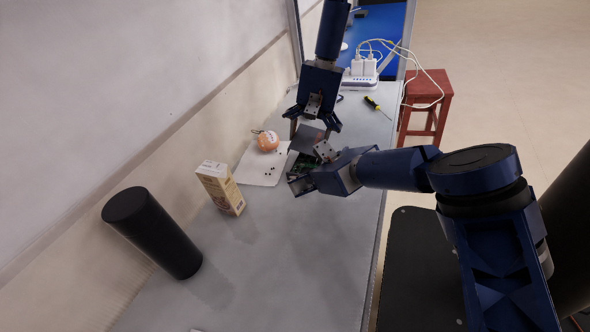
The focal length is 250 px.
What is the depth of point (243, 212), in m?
0.551
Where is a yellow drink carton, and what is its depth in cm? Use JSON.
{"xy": [221, 177], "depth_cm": 46.8}
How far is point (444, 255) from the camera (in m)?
0.740
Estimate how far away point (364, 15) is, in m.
1.513
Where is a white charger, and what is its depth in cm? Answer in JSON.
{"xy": [368, 64], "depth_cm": 83.7}
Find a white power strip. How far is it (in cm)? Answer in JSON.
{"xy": [365, 82], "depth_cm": 83.6}
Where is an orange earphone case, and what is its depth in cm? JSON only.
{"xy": [272, 143], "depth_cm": 67.1}
